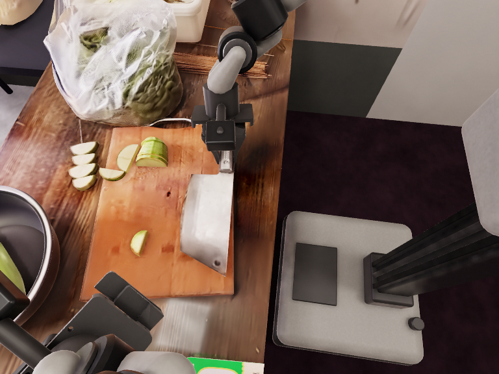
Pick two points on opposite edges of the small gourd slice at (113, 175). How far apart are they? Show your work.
Physical size ≈ 4.6 cm
Edges: (99, 173), (123, 177)
Size in the image = sqrt((123 - 99)^2 + (177 - 173)^2) = 24 px
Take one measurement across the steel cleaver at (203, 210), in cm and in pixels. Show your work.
Physical size ≈ 8.5 cm
Edges: (182, 209), (231, 213)
Size in the image = sqrt((231 - 182)^2 + (213 - 209)^2) = 49 px
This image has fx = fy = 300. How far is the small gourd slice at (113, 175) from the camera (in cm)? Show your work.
Distance = focal length * physical size / size in the image = 300 * 4.6 / 24 = 57.5 cm
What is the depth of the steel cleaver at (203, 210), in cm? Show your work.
Distance = focal length * physical size / size in the image = 300 * 8.5 / 49 = 52.0 cm
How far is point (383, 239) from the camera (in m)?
1.11
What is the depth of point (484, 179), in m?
0.35
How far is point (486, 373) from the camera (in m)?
1.09
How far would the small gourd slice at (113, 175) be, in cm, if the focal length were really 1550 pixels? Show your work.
Distance = focal length * physical size / size in the image = 1550 * 4.6 / 24 = 297.1 cm
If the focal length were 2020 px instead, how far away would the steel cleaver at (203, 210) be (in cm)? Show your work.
Distance = focal length * physical size / size in the image = 2020 * 8.5 / 49 = 350.4 cm
